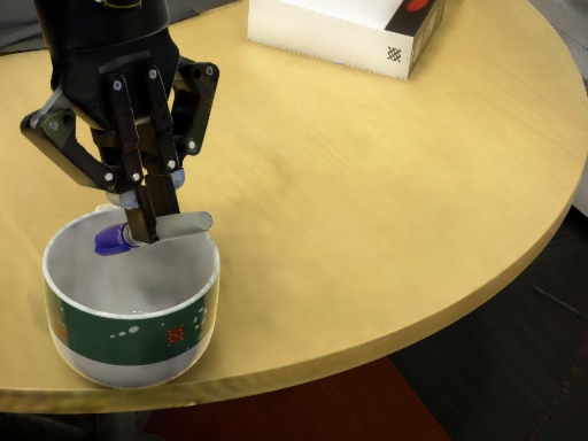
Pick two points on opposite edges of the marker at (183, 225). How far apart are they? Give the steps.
Physical size ≈ 1.5 cm
Edges: (181, 212), (186, 236)
Apparent size = sqrt((186 - 181)^2 + (236 - 212)^2) = 25 px
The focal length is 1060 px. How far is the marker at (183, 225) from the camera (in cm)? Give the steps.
Depth = focal length * physical size / apparent size = 1060 * 1.5 / 25 = 63.6 cm
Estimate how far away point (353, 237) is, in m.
0.90
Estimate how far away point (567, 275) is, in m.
2.05
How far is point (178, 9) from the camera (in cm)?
120.0
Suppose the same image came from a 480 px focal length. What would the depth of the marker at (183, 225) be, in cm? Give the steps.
Depth = focal length * physical size / apparent size = 480 * 1.5 / 25 = 28.8 cm
